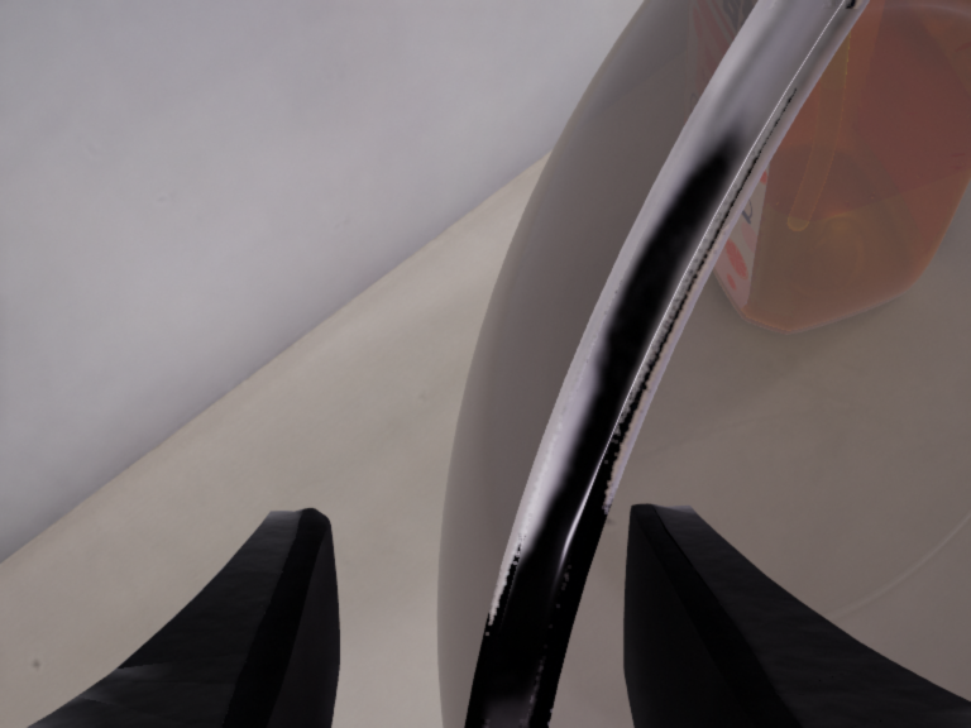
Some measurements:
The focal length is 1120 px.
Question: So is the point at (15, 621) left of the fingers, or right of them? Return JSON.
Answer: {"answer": "left"}

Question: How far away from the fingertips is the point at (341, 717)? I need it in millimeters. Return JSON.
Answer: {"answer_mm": 276}

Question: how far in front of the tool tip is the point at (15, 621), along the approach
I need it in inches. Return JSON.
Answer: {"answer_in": 10}

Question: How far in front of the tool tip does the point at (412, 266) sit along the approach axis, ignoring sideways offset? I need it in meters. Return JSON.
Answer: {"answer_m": 0.33}

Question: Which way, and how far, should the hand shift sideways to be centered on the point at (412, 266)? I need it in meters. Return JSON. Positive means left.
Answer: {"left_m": 0.02}

